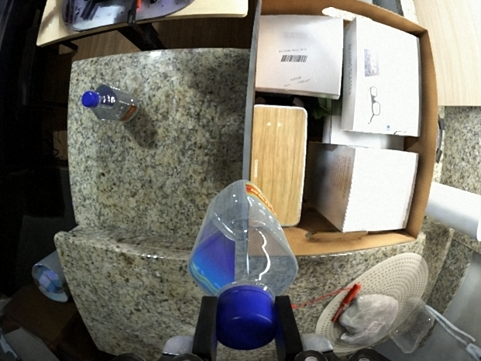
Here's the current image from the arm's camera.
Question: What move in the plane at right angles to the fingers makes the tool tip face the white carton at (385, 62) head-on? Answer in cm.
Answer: 24.1 centimeters right, 20.9 centimeters up.

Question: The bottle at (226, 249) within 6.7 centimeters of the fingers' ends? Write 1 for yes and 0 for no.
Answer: 1

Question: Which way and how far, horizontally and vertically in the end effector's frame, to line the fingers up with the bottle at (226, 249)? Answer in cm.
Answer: 1.0 centimeters left, 2.3 centimeters up.

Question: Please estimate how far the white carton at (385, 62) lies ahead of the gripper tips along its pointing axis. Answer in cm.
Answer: 22.0 centimeters.

